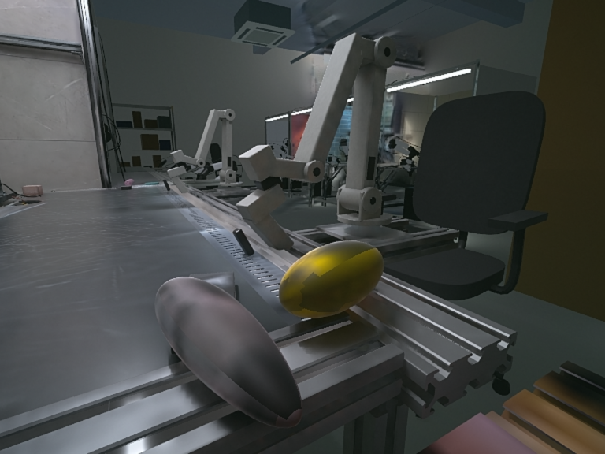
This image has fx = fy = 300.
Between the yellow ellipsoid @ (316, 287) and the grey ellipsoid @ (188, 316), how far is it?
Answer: Approximately 7.1 centimeters
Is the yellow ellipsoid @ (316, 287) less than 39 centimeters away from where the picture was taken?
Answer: Yep
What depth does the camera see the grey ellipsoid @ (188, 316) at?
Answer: Approximately 15.2 centimeters
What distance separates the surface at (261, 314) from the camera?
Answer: Approximately 23.0 centimeters
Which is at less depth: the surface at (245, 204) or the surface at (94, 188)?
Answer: The surface at (245, 204)
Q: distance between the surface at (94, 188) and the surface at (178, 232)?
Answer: Approximately 85.2 centimeters
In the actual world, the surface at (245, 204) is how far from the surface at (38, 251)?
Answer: Approximately 27.8 centimeters
